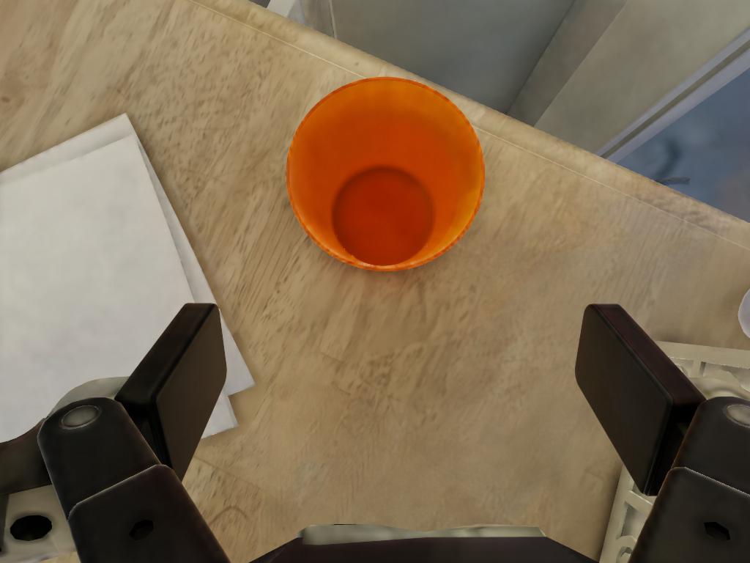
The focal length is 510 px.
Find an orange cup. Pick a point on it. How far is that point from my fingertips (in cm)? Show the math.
Where the fingertips would meet: pixel (396, 310), depth ~ 13.4 cm
Orange cup: pixel (355, 177), depth ~ 27.8 cm
Forward = object depth - fingertip depth = 27.8 - 13.4 = 14.4 cm
Right of the fingertips ~ -1.6 cm
Down from the fingertips ~ -6.5 cm
Total distance = sqrt(forward**2 + right**2 + down**2) = sqrt(14.4**2 + (-1.6)**2 + (-6.5)**2) = 15.9 cm
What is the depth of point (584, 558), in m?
0.060
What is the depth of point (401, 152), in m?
0.257
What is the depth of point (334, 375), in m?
0.273
